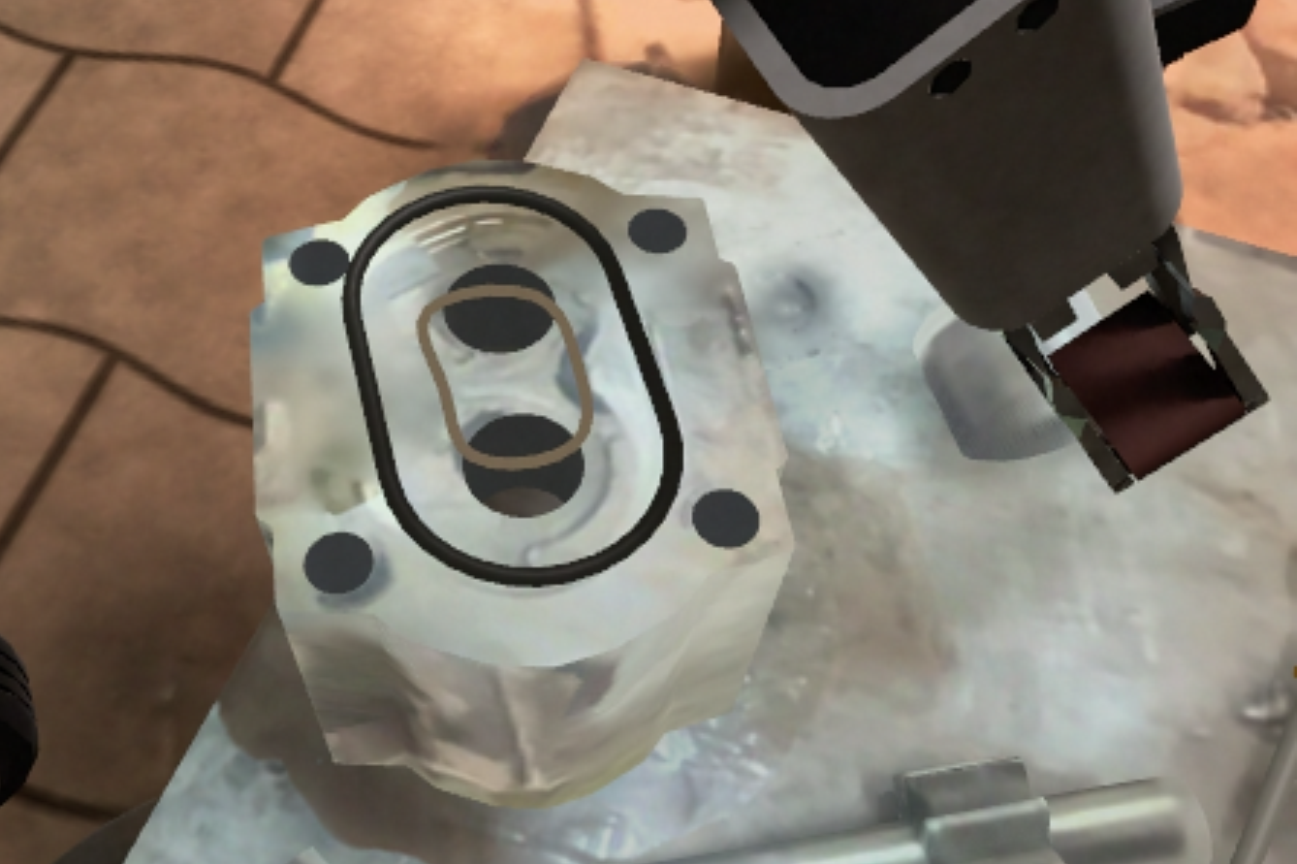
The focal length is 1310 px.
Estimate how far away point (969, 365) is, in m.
0.328
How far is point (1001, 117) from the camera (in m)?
0.159
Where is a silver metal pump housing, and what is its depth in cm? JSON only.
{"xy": [559, 667], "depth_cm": 22.7}
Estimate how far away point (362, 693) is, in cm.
26.3
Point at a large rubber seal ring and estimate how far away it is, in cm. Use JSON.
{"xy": [370, 251], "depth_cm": 26.9}
